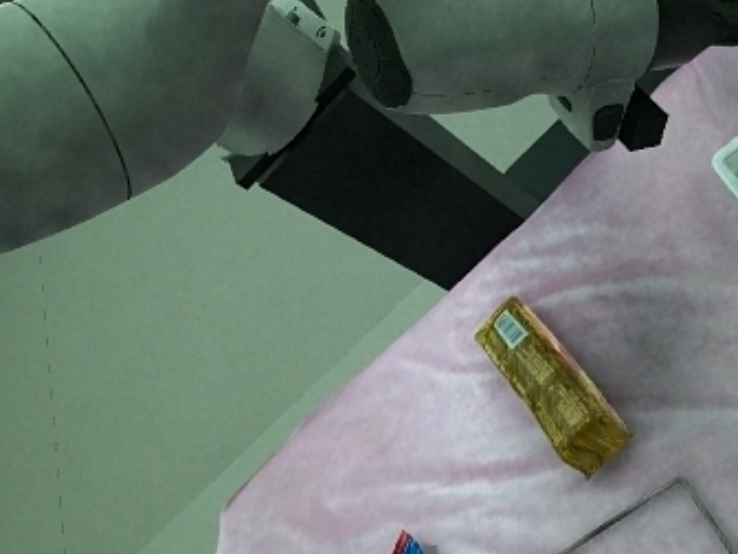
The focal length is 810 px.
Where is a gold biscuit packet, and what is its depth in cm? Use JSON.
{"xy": [530, 366], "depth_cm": 69.6}
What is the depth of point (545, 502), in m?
0.695
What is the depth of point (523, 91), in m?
0.490
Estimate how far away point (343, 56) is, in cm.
81.3
